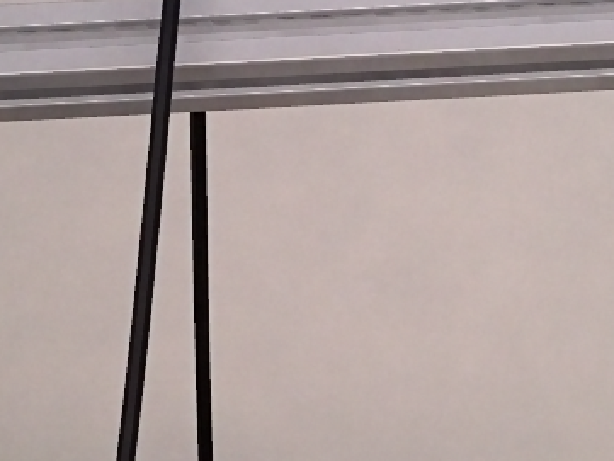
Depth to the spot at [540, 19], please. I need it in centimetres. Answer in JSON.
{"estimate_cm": 116}

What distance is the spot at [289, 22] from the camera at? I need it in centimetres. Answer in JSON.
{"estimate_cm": 116}

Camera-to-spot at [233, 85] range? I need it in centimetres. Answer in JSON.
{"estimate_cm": 116}

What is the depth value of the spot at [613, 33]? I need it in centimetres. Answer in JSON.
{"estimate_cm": 115}

